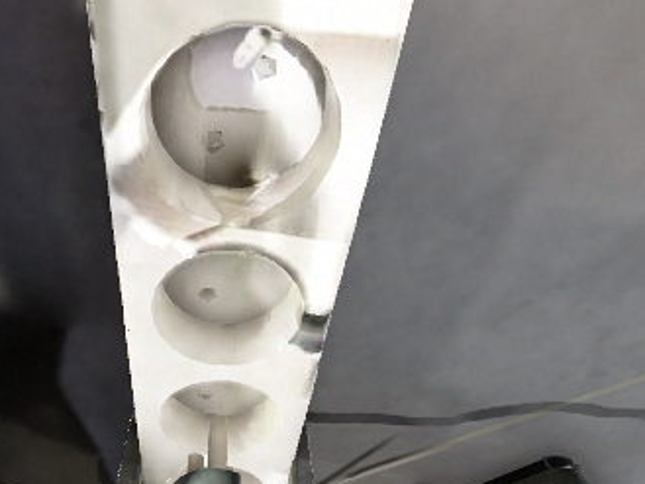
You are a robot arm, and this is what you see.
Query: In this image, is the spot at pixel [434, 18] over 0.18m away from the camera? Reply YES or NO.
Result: NO
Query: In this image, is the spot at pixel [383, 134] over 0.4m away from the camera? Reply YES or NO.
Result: NO
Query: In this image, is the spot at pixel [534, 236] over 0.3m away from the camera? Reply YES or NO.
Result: NO
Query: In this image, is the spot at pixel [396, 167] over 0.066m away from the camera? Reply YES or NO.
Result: YES
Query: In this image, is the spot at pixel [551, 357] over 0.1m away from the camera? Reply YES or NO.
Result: YES
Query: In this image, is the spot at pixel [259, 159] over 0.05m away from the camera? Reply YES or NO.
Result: YES
